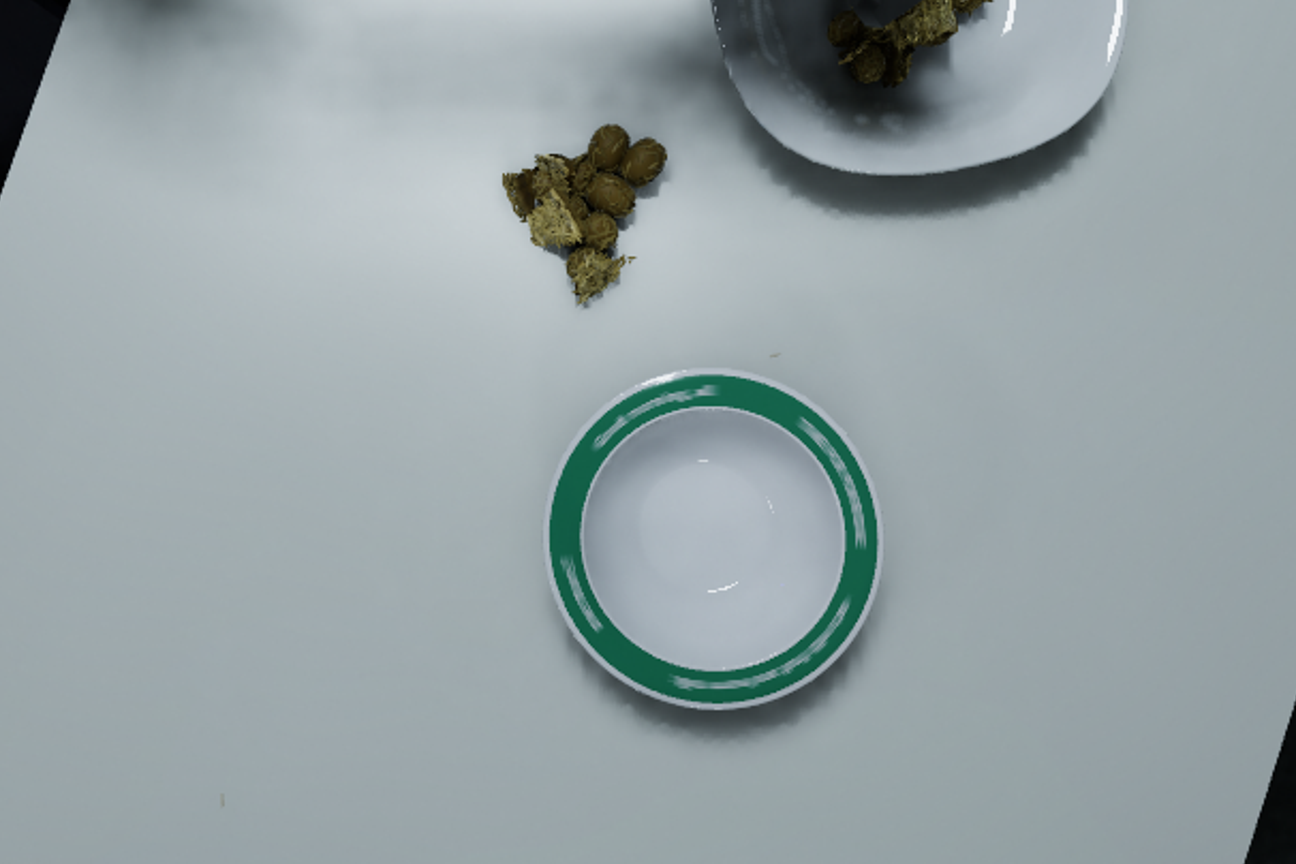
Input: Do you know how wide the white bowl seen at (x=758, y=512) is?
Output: 6.6in
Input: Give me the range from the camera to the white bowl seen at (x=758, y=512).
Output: 23.7in
